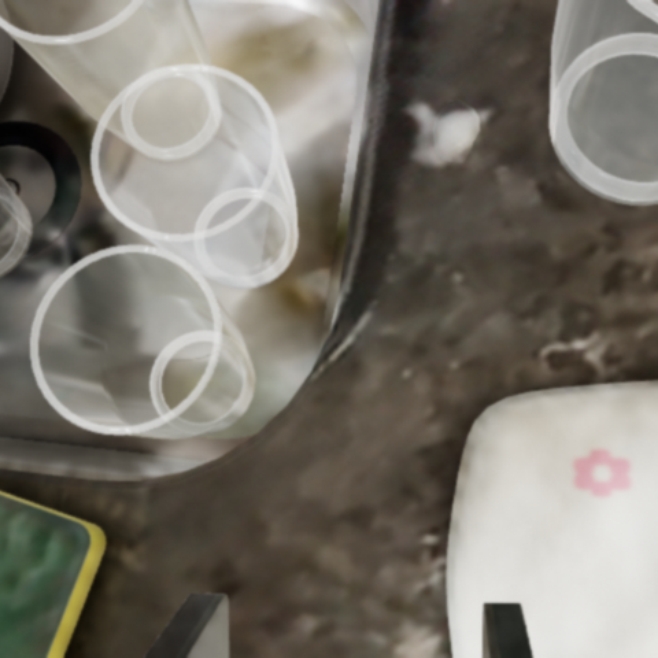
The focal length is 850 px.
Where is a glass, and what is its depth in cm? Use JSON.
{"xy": [137, 314], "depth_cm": 42.7}
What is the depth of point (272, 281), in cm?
47.6
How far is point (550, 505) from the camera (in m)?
0.288
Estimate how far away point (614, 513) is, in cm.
28.7
